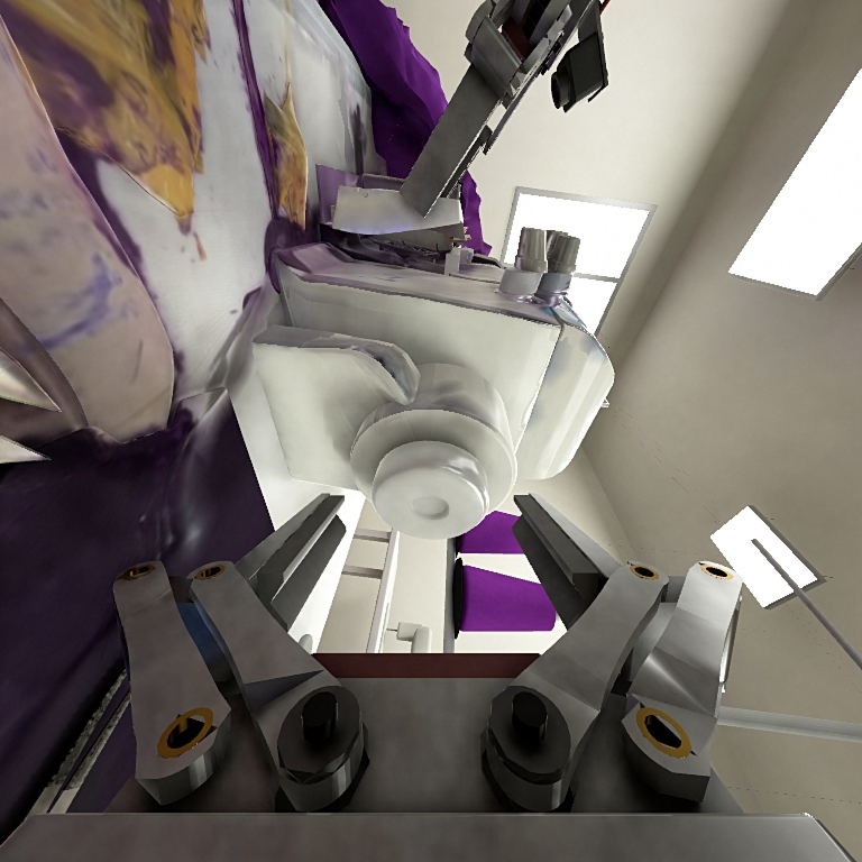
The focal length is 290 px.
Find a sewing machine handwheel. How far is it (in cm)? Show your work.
Pixel: (456, 501)
Edges: (371, 490), (488, 490)
Size in pixels = 488 - 371 = 117 px
Real size: about 6.1 cm
Depth = focal length * real size / size in pixels = 290 * 6.1 / 117 = 15.1 cm
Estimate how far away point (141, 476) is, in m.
0.10
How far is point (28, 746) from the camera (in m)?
0.08
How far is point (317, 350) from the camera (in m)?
0.15
